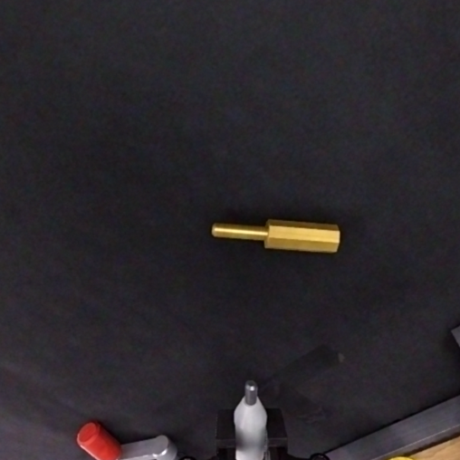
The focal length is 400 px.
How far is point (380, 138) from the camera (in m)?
0.13
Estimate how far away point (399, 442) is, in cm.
22.7
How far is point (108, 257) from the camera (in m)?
0.16
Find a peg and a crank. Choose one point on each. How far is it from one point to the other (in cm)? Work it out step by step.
Peg: at (311, 233), depth ≈ 14.2 cm
Crank: at (123, 455), depth ≈ 24.0 cm
Difference across the image ≈ 16.2 cm
Depth difference = 24.0 - 14.2 = 9.8 cm
Distance = √(difference across the image² + depth difference²) = √(16.2² + 9.8²) = 18.9 cm
